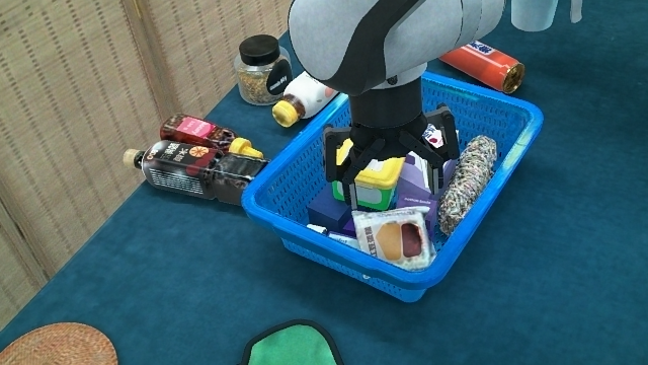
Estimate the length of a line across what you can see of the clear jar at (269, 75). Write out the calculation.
Physical size ≈ 9.2 cm
Edge pixels: (237, 81), (292, 72)
Apparent size = √((292 - 237)² + (81 - 72)²) = 56 px
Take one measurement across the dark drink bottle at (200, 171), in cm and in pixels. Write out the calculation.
Physical size ≈ 7.1 cm
Edge pixels: (195, 196), (205, 147)
Apparent size = √((205 - 195)² + (196 - 147)²) = 50 px
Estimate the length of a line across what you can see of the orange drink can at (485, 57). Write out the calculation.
Physical size ≈ 5.3 cm
Edge pixels: (475, 77), (491, 47)
Apparent size = √((491 - 475)² + (77 - 47)²) = 34 px
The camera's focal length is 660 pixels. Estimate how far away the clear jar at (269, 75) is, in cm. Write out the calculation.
Depth = focal length · physical size / apparent size = 660 · 9.2 / 56 = 108.4 cm
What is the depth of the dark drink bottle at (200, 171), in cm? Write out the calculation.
Depth = focal length · physical size / apparent size = 660 · 7.1 / 50 = 93.7 cm
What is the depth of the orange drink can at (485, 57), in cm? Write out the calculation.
Depth = focal length · physical size / apparent size = 660 · 5.3 / 34 = 102.9 cm
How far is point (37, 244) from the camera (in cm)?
150.0
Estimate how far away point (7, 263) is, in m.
1.447
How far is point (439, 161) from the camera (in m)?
0.722
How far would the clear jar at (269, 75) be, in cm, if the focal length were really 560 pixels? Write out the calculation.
Depth = focal length · physical size / apparent size = 560 · 9.2 / 56 = 92.0 cm
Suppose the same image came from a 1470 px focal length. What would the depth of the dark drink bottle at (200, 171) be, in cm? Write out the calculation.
Depth = focal length · physical size / apparent size = 1470 · 7.1 / 50 = 208.7 cm
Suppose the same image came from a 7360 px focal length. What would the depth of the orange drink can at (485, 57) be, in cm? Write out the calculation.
Depth = focal length · physical size / apparent size = 7360 · 5.3 / 34 = 1147.3 cm
